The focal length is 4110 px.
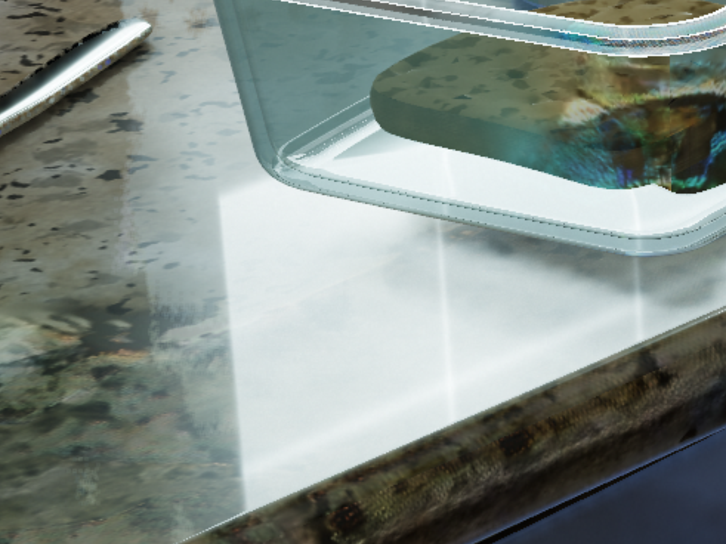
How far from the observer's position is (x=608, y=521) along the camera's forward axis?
3.159ft

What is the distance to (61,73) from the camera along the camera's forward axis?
112.4cm

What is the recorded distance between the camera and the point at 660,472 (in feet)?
3.19

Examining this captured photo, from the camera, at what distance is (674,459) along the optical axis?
0.97 meters

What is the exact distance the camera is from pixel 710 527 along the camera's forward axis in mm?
990

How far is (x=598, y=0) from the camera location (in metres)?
1.06

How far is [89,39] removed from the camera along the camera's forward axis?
1.15 metres
